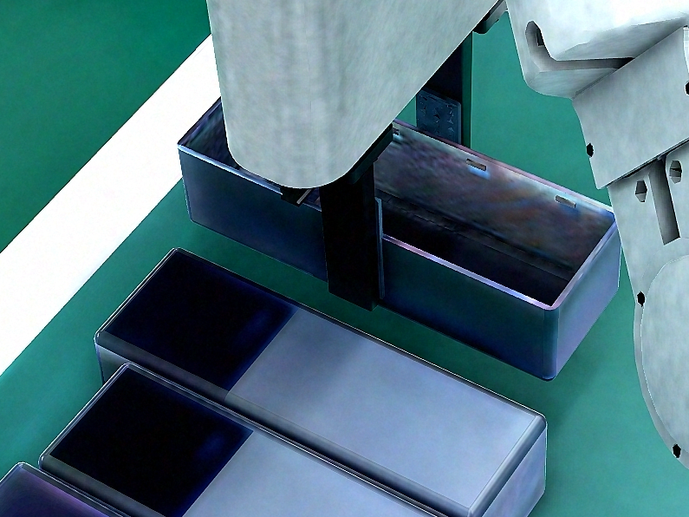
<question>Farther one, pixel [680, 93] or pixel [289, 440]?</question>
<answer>Pixel [289, 440]</answer>
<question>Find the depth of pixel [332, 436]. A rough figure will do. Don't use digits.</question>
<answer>Seventy-seven centimetres</answer>
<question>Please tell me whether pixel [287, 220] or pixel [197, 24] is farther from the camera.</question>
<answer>Pixel [197, 24]</answer>
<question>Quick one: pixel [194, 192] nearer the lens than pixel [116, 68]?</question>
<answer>Yes</answer>
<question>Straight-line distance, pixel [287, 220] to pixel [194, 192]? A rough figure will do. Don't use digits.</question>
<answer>Four centimetres</answer>
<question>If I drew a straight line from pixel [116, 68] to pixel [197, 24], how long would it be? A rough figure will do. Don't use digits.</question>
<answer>Four centimetres</answer>
